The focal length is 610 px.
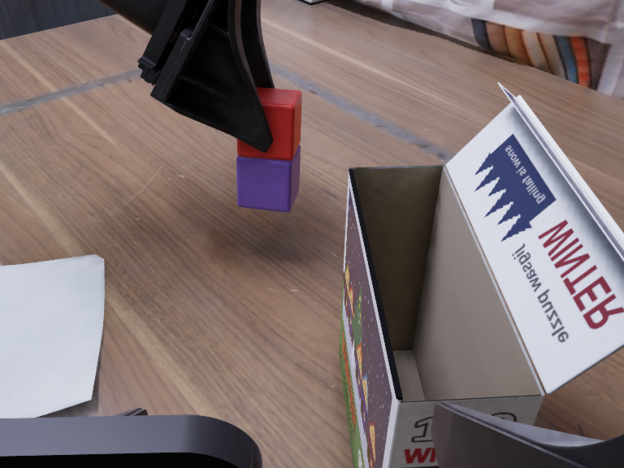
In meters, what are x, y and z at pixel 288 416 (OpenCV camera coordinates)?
(-0.014, 0.114, 0.384)

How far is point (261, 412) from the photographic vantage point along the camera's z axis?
386 mm

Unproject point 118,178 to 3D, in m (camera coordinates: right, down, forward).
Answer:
(-0.187, -0.054, 0.593)

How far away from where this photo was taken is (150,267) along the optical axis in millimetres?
492

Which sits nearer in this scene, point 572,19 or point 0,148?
point 0,148

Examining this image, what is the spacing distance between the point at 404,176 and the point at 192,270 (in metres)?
0.22

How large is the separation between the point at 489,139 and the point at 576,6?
20.17 inches

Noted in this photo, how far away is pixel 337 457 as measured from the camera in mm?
362

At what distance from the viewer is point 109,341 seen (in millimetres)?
431

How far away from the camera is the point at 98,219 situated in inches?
21.31

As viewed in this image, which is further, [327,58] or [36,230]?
[327,58]

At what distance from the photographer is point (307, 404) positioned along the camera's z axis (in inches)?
15.39

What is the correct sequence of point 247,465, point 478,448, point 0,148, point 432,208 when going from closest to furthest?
point 247,465
point 478,448
point 432,208
point 0,148

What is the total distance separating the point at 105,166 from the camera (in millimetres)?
610

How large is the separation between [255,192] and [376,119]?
27.9 centimetres

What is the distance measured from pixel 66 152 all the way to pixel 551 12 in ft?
1.92

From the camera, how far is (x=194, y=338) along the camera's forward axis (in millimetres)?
434

